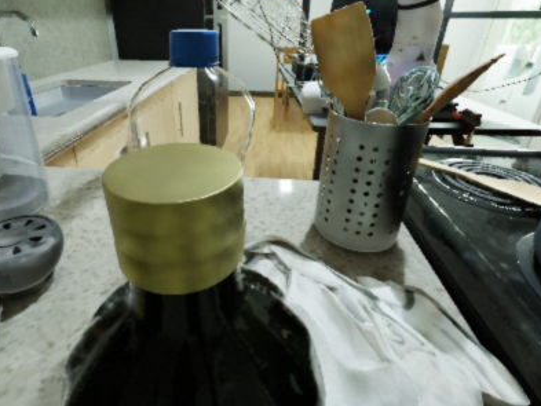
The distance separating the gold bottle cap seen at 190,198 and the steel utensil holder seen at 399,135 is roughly 34 cm.
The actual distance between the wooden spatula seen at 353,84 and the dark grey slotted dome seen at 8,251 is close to 42 cm.
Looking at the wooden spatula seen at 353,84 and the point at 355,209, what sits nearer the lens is the wooden spatula seen at 353,84.
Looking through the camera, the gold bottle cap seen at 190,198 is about 6 cm away.
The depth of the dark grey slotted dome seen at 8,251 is 30 cm.
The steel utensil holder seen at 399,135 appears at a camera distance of 35 cm.
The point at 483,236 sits 42 cm from the camera.
